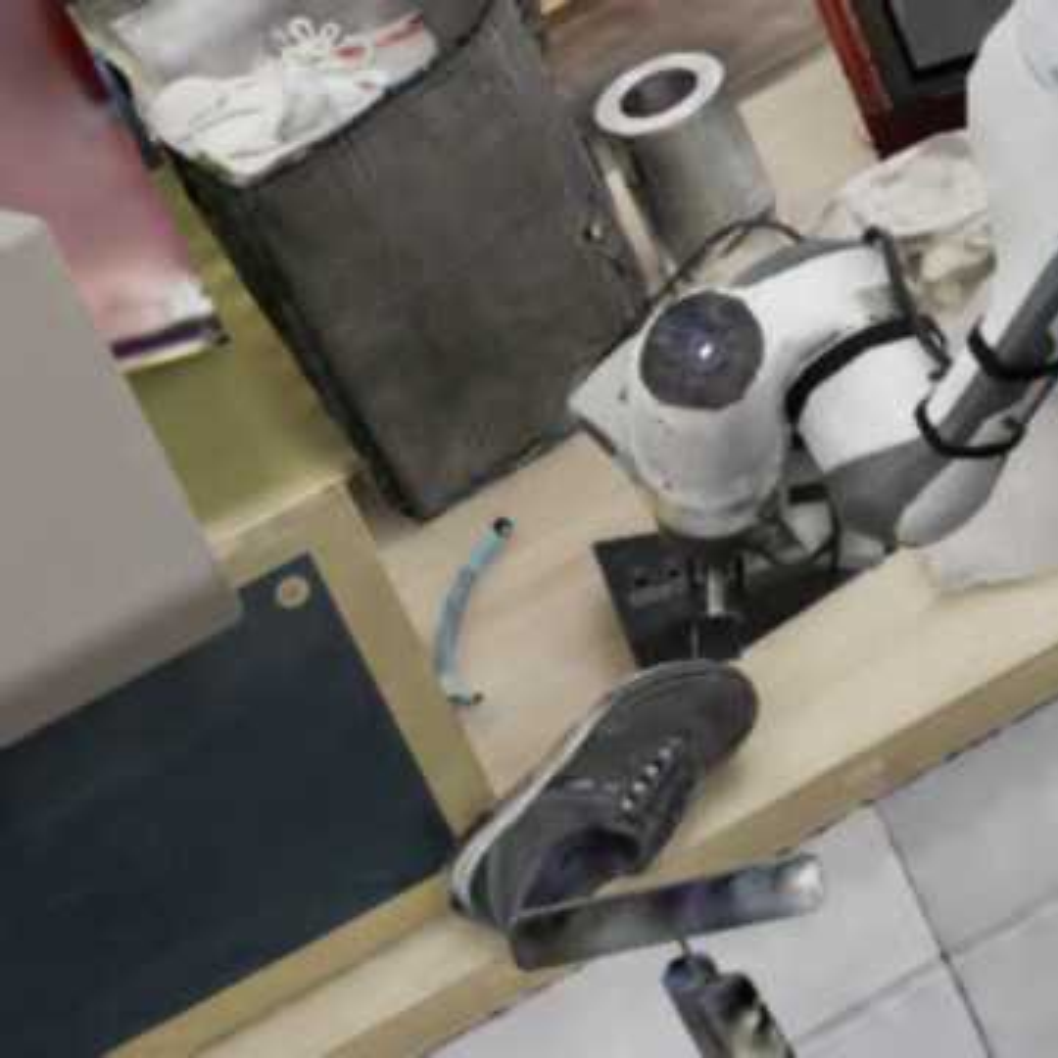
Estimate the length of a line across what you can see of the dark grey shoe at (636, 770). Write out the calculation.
Actual size ≈ 23.8 cm
Opposite edges: (477, 925), (740, 670)
Apparent size = √((740 - 477)² + (925 - 670)²) = 366 px
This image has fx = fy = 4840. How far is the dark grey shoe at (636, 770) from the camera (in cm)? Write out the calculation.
Distance from the camera = focal length × actual size / apparent size = 4840 × 23.8 / 366 = 314.7 cm
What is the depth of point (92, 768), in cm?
301.5
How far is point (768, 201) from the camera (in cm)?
362.7
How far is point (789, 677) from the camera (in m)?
3.237
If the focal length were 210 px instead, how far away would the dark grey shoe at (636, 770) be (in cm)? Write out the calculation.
Distance from the camera = focal length × actual size / apparent size = 210 × 23.8 / 366 = 13.7 cm
